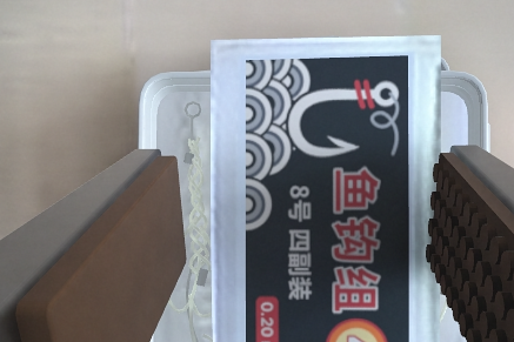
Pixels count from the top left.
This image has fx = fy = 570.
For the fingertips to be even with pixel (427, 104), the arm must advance 0.012 m.
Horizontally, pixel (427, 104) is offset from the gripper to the right.
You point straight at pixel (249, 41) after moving 0.011 m to the left and 0.026 m up.
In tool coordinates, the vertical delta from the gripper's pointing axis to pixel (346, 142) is 0.010 m up.
